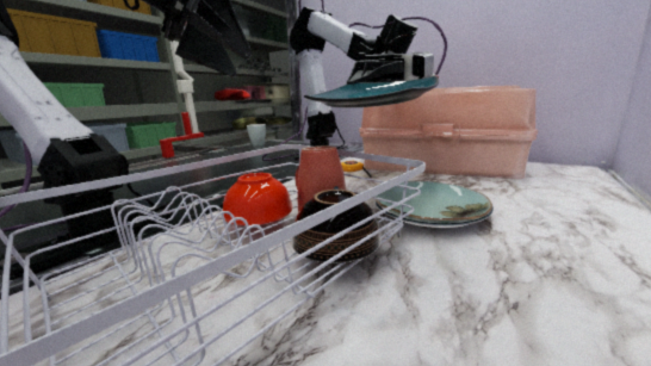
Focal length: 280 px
Where along the depth axis is the teal plate at (410, 90), counting from the camera?
=> 13.2 inches
So how far away from us is point (386, 256) in this picture?
=> 14.5 inches
How far does the white wire dish rack at (87, 327) sit from point (286, 340)?
=> 6.3 inches
Work out how far the white wire dish rack at (87, 327) is from the camera's viewpoint.
=> 5.3 inches
Which is farther away in this picture, point (463, 197) or point (516, 41)?
=> Point (516, 41)
Where along the depth axis is point (286, 340), counting from the camera?
=> 10.1 inches
What depth would a depth sensor at the camera report for point (643, 261)?
=> 12.4 inches
How far back from the lens is point (422, 333)?
=> 9.8 inches
